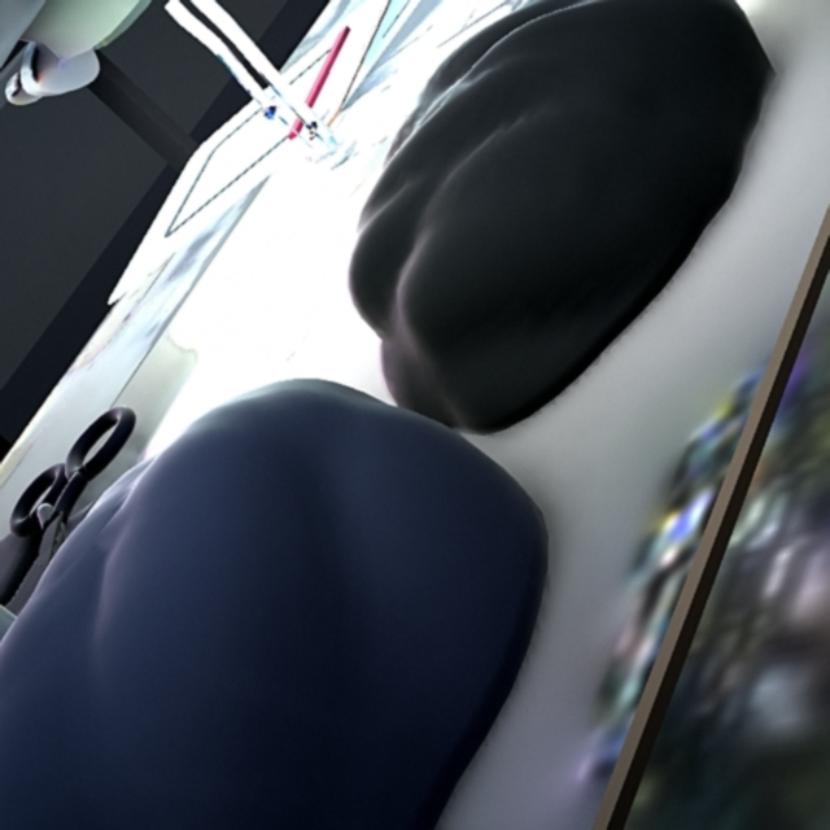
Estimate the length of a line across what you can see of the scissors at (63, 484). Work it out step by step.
Actual span ≈ 6.4 cm
Edges: (32, 534), (111, 408)
Apparent span = √((111 − 32)² + (534 − 408)²) = 149 px
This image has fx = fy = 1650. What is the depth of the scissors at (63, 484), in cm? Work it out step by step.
Distance = focal length × actual span / apparent span = 1650 × 6.4 / 149 = 70.9 cm
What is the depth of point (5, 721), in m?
0.344
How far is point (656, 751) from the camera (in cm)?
30.2
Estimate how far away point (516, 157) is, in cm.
43.1
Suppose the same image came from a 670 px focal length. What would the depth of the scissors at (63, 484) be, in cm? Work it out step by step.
Distance = focal length × actual span / apparent span = 670 × 6.4 / 149 = 28.8 cm
